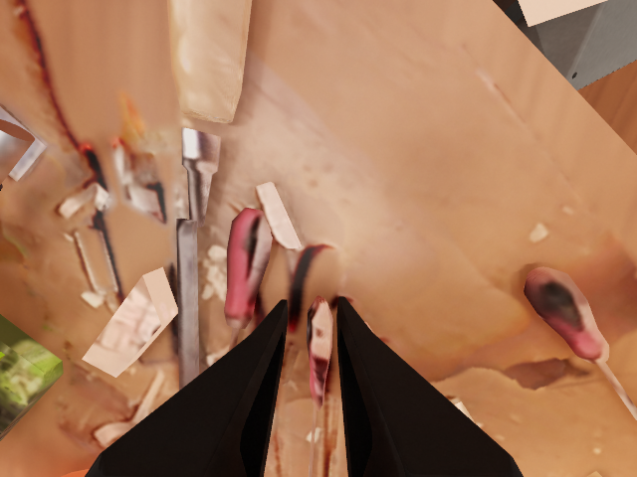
> Give the straight-line distance between the spot at pixel (172, 46) and the tool tip. Measure in metres.
About 0.119 metres
> In the camera on the hand, the wooden handled chisel located at (222, 54) is how much up or down from the gripper center line? Measure in metres.
Up by 0.104 metres
> Report the horizontal and vertical correction that brings the gripper in line with the spot at pixel (201, 175). Measure in metres.
Left by 0.047 metres and up by 0.062 metres
> Relative to the gripper's current aim, how far over and up or down is the spot at pixel (202, 150)? Measure in metres.
Left by 0.044 metres and up by 0.072 metres
> What's the along-axis gap between the gripper tips and the wooden handled chisel located at (222, 54)? Measure in metres.
About 0.019 metres
> The wooden handled chisel located at (222, 54), left or right of the fingertips, and how much? Measure in metres.
Left by 0.032 metres
> How much more must the gripper move forward for its fingers to be level with the spot at pixel (202, 150)? Measure in metres.
About 0.012 metres
